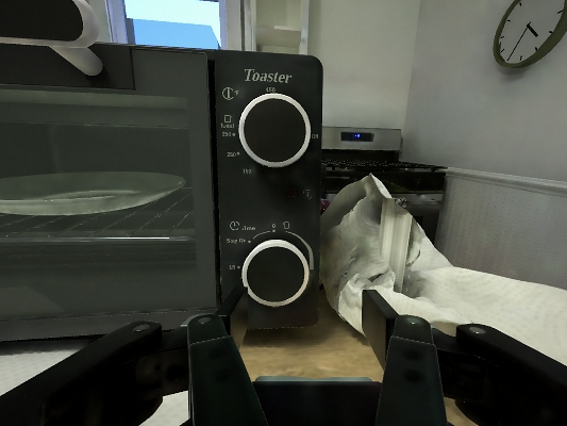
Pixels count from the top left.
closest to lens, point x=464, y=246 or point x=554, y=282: point x=554, y=282
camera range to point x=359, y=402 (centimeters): 5.5
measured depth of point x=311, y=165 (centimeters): 17.3
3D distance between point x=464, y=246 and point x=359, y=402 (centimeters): 176.5
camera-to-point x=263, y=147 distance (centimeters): 15.3
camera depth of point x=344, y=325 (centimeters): 22.0
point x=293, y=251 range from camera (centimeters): 16.2
